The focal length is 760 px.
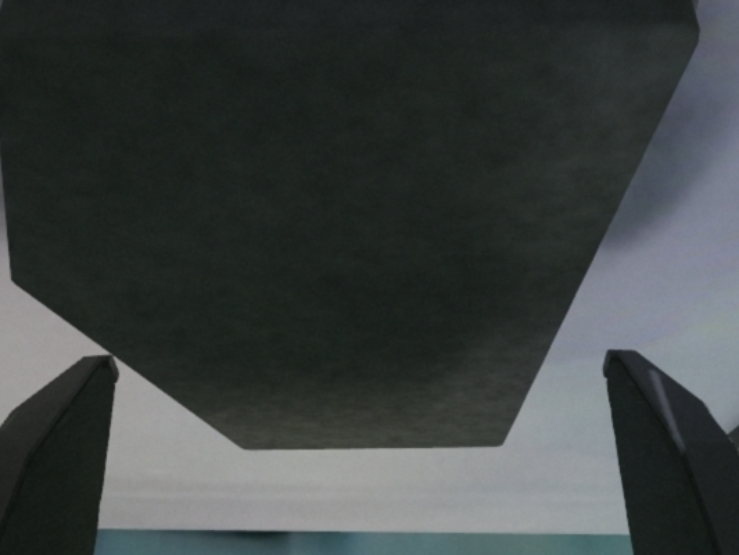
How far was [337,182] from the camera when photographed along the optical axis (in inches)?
2.68

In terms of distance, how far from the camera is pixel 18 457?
10.0 centimetres

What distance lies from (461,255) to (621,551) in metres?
0.415

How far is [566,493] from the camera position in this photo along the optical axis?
0.323 metres

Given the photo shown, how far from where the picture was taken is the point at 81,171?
6.6cm

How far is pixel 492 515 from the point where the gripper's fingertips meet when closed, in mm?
262

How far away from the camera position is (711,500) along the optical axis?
93 mm

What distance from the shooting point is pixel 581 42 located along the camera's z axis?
0.175 ft

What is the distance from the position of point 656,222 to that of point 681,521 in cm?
5.3

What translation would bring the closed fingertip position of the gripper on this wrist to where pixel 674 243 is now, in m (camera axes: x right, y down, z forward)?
(0.056, -0.021, 0.005)

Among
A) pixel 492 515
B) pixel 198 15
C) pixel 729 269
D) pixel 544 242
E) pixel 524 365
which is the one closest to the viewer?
pixel 198 15

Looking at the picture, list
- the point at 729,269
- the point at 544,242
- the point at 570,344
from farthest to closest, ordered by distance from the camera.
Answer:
the point at 570,344 > the point at 729,269 > the point at 544,242

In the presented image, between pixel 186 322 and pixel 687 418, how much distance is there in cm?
6.9

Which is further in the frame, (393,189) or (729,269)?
(729,269)

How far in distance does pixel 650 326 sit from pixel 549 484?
0.158 meters

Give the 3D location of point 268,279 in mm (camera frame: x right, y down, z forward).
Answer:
(-11, 0, 85)

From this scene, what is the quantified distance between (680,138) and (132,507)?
30.1 cm

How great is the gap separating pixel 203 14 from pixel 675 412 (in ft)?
0.281

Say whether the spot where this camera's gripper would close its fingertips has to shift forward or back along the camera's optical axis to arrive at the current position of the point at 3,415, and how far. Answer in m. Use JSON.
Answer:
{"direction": "forward", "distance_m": 0.090}

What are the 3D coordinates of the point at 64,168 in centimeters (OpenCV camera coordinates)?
(-2.6, -0.9, 6.6)

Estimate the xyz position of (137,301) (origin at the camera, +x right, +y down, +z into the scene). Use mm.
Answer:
(-27, 3, 89)

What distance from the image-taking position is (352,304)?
0.296 feet

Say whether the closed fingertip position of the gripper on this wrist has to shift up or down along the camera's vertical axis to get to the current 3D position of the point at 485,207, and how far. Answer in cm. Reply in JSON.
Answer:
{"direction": "up", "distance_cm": 2.2}

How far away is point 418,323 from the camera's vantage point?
0.095m

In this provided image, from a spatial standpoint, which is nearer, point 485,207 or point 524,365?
point 485,207

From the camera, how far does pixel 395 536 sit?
1.422 ft

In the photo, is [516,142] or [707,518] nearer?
[516,142]
